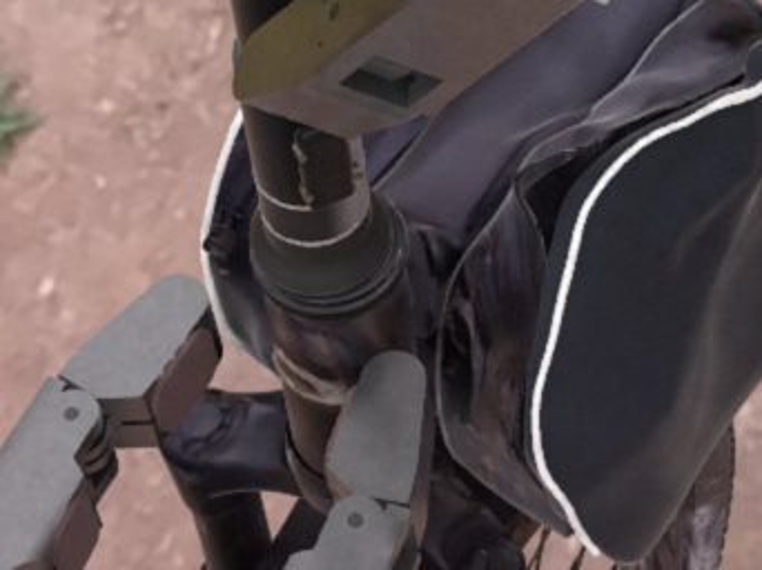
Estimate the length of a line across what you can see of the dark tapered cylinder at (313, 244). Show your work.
True size ≈ 4.4 cm
Endpoints: (254, 254), (391, 232)
Size in the image = √((391 - 254)² + (254 - 232)²) = 139 px
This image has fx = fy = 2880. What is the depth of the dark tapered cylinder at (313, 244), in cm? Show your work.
Distance from the camera = focal length · true size / size in the image = 2880 · 4.4 / 139 = 91.2 cm
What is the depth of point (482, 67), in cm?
72.5
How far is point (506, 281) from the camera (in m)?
0.939
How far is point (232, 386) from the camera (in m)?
1.868
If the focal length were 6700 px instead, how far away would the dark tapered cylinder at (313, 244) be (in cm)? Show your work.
Distance from the camera = focal length · true size / size in the image = 6700 · 4.4 / 139 = 212.1 cm
